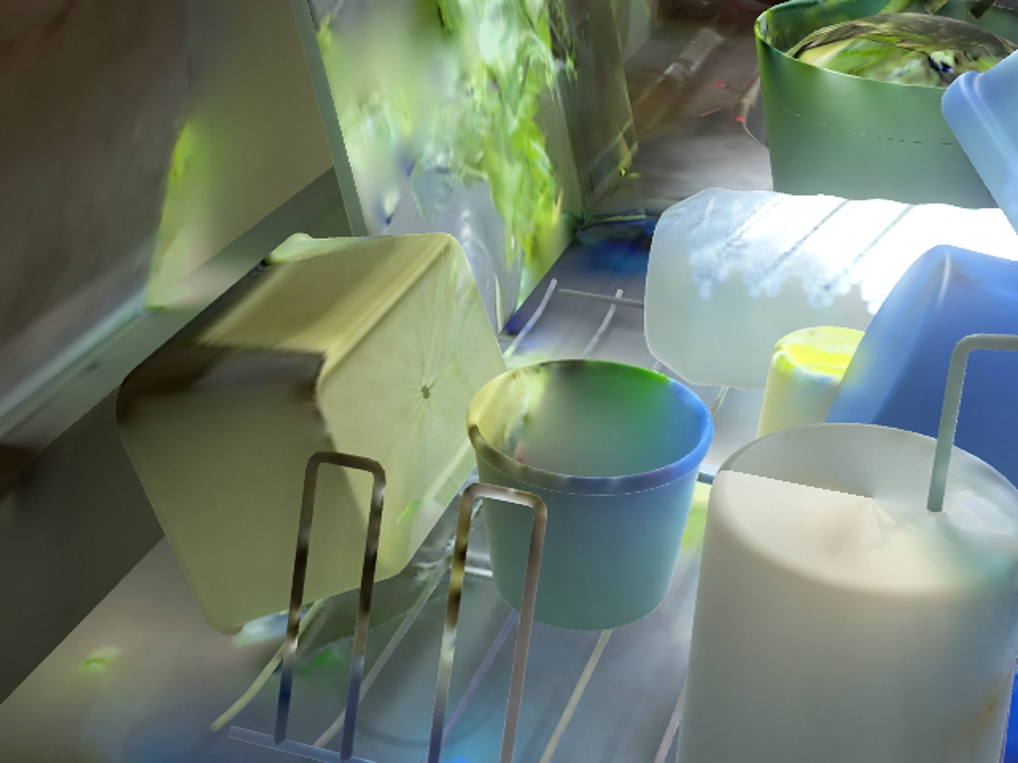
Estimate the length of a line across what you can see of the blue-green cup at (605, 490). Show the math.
Actual span ≈ 8.6 cm
Opposite edges: (573, 359), (637, 621)
Span in the image = √((637 − 573)² + (621 − 359)²) = 270 px
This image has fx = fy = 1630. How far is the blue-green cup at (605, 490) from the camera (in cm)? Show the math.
Distance from the camera = focal length × actual span / span in the image = 1630 × 8.6 / 270 = 51.9 cm
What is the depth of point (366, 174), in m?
0.585
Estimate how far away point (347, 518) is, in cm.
47.2
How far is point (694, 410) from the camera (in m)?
0.503
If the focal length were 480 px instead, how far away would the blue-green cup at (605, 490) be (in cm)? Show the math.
Distance from the camera = focal length × actual span / span in the image = 480 × 8.6 / 270 = 15.3 cm
